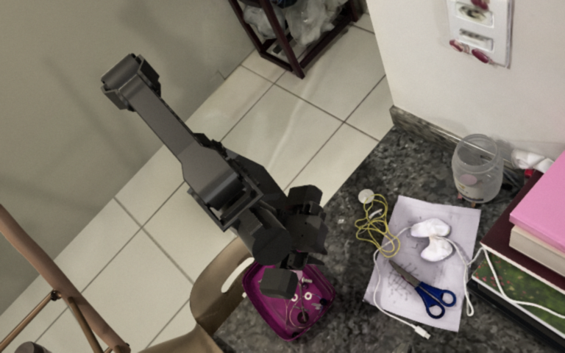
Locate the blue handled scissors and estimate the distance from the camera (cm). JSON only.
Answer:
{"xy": [425, 296], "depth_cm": 78.7}

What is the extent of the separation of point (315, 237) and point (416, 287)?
241 mm

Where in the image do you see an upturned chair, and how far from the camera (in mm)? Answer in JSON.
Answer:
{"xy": [19, 234], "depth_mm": 685}

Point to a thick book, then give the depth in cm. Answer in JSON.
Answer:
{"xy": [532, 251], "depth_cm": 64.7}

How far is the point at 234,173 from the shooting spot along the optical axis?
636 millimetres

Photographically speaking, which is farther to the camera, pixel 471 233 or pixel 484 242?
pixel 471 233

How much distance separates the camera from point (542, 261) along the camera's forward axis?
0.648 metres

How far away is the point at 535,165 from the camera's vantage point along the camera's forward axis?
0.718 metres

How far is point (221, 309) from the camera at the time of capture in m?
0.972

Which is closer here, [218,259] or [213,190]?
[213,190]

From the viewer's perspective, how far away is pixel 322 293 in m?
0.860

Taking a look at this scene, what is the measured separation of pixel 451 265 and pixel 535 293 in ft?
0.516

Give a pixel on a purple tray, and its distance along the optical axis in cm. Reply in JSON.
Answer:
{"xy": [274, 312], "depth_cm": 87.5}

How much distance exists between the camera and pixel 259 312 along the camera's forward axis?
85.8 centimetres

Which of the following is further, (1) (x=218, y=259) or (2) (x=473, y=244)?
(1) (x=218, y=259)

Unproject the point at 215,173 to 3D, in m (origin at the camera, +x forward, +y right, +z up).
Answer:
(0.636, -0.091, 0.004)

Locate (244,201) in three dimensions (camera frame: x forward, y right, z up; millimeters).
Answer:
(640, -52, -35)

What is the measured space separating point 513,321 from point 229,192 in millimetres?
476

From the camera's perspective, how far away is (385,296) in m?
0.817

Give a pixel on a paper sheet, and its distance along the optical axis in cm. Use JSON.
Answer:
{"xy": [407, 257], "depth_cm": 83.7}

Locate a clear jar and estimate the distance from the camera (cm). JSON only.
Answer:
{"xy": [484, 188], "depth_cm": 77.4}

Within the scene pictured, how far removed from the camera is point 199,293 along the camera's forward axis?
3.061ft

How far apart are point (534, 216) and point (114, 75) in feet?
2.109
